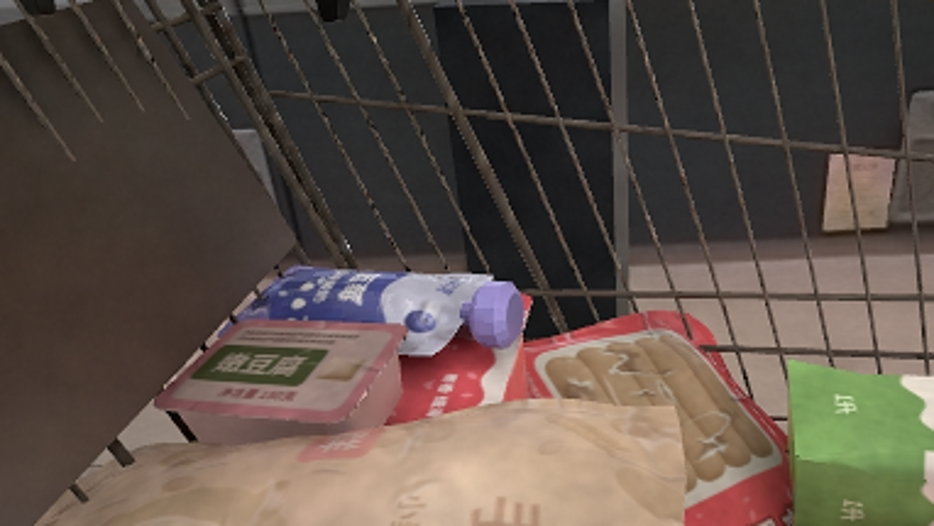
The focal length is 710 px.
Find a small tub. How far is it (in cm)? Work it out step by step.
Position in the image: (331, 373)
Edges: (173, 379), (400, 386)
Span in pixels = √((400 - 173)² + (386 - 379)²) = 227 px
Real span ≈ 9.4 cm
Depth = focal length · real span / span in pixels = 710 · 9.4 / 227 = 29.4 cm
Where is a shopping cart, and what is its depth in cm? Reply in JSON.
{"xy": [157, 206], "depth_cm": 31.8}
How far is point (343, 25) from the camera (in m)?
1.28
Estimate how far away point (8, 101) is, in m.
0.27
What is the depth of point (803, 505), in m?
0.34
